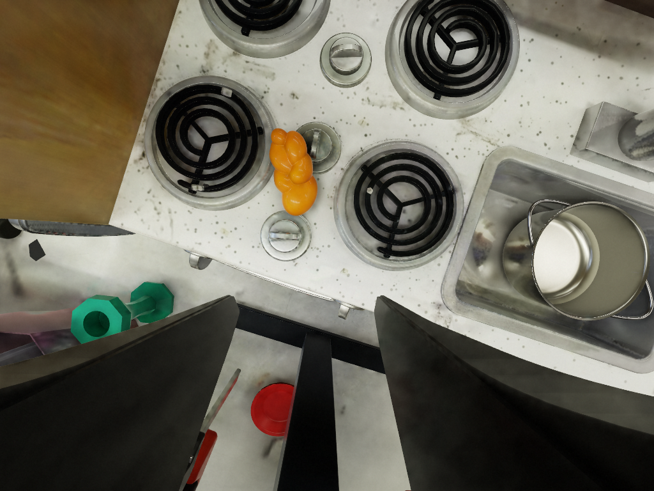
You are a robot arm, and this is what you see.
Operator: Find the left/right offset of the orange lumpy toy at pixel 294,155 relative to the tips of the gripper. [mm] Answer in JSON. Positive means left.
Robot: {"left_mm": 21}
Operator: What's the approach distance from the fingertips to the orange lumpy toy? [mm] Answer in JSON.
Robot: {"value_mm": 168}
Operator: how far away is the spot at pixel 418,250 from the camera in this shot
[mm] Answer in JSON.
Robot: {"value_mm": 256}
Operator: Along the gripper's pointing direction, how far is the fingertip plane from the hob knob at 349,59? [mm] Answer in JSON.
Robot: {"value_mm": 248}
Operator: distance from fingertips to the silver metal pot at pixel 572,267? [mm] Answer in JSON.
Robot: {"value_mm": 404}
